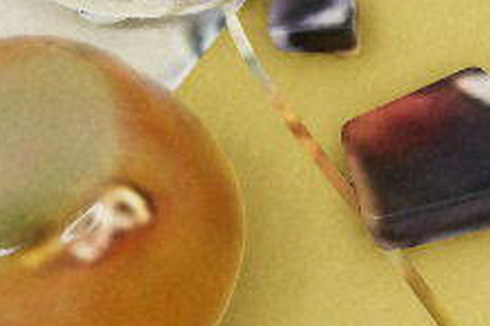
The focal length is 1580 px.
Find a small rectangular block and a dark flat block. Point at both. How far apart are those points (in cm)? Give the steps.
Small rectangular block: pixel (307, 14), depth ~ 51.4 cm
Dark flat block: pixel (462, 125), depth ~ 48.0 cm
Difference across the image ~ 5.7 cm
Depth difference = 51.4 - 48.0 = 3.4 cm
Straight-line distance = sqrt(difference across the image**2 + depth difference**2) = sqrt(5.7**2 + 3.4**2) = 6.6 cm
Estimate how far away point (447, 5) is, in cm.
52.0
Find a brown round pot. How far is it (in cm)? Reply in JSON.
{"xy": [108, 213], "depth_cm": 41.7}
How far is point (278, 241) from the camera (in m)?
0.490
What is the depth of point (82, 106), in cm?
43.4
